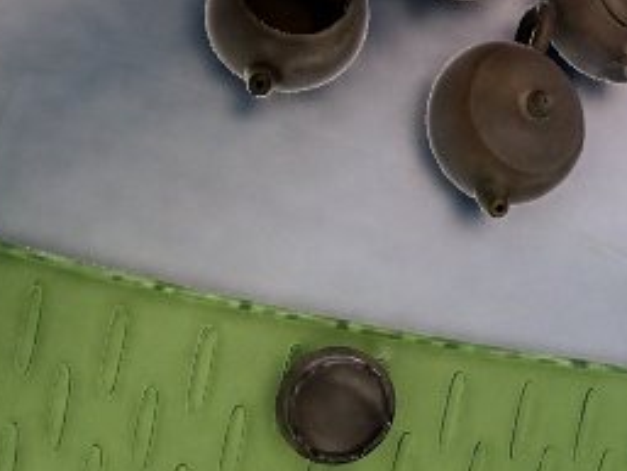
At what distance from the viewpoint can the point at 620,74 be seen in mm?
282

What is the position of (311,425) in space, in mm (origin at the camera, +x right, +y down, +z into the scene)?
(-1, 82, 259)

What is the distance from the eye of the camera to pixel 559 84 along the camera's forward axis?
264 millimetres

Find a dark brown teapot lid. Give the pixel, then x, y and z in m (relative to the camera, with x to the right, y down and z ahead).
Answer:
[523, 118], at (0.092, -0.050, 0.256)

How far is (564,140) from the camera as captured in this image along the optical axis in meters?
0.26

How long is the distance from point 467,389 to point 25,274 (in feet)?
0.70

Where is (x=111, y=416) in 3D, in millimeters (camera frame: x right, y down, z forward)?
(-90, 82, 260)

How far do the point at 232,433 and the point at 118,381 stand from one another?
0.183 feet

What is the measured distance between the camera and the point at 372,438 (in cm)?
25.7

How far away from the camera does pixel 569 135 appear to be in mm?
263

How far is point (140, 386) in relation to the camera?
264 millimetres

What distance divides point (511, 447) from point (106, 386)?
0.20 m

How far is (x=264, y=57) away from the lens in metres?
0.25

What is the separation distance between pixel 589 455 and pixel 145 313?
0.789 feet

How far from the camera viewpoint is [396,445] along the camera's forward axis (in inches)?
11.07
